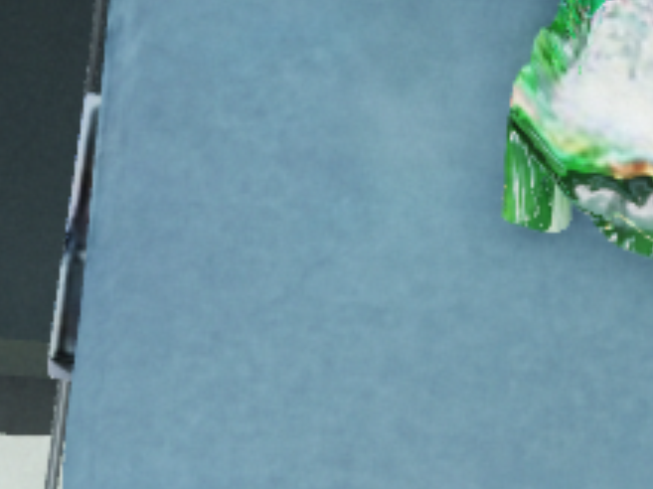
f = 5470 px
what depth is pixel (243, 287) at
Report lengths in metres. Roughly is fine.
Approx. 2.1 m
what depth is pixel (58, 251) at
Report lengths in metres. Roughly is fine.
Approx. 2.7 m
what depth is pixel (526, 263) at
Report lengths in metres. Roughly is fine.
Approx. 2.1 m
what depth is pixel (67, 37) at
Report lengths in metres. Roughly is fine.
Approx. 2.8 m
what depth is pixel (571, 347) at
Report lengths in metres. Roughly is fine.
Approx. 2.1 m
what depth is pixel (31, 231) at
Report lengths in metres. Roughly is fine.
Approx. 2.7 m
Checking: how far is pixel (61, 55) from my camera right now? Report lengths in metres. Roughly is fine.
Approx. 2.8 m
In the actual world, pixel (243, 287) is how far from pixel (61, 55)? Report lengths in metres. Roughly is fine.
Approx. 0.7 m
